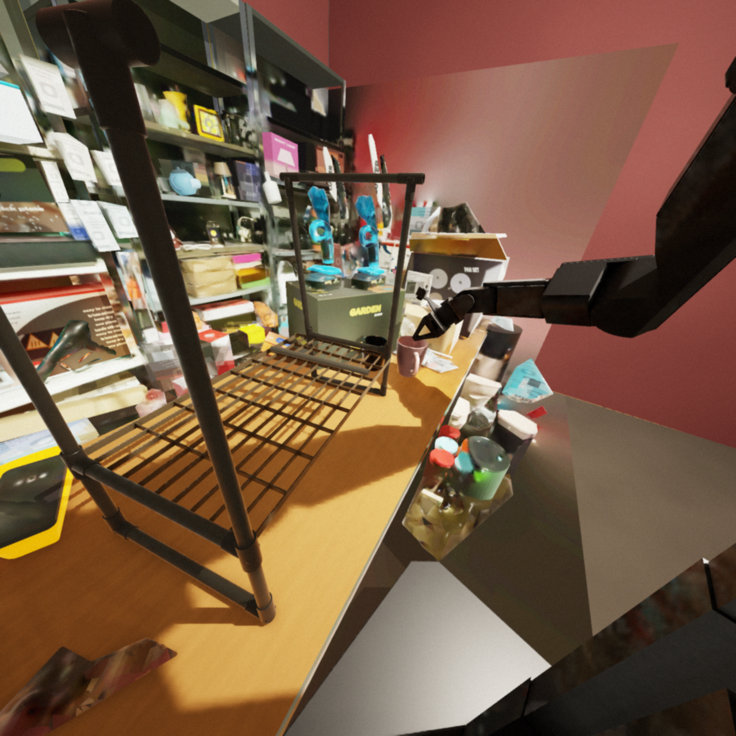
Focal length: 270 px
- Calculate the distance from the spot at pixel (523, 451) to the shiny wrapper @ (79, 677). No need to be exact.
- 136 centimetres
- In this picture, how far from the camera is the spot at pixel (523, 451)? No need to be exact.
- 120 centimetres
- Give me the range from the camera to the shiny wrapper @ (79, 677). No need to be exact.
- 27 centimetres
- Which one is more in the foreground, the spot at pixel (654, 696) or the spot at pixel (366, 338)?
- the spot at pixel (654, 696)
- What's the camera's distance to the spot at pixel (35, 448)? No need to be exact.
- 96 centimetres
